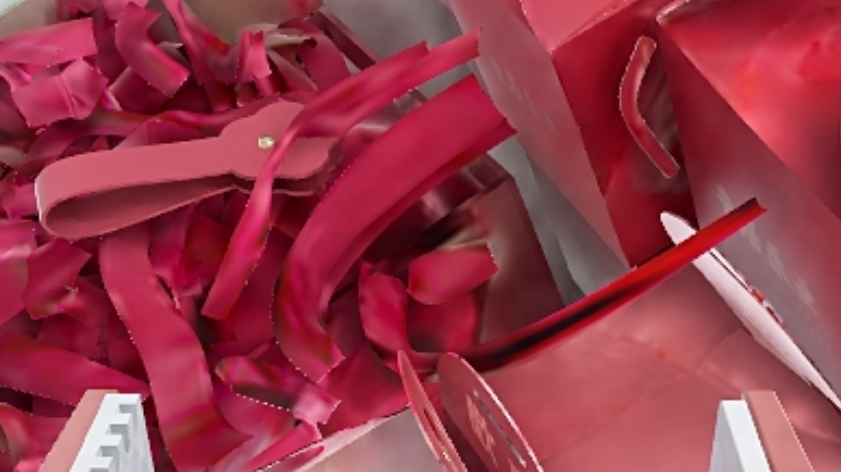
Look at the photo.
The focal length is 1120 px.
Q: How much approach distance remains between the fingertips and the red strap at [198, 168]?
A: 201 mm
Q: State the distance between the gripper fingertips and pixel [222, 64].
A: 319 mm
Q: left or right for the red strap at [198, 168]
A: left
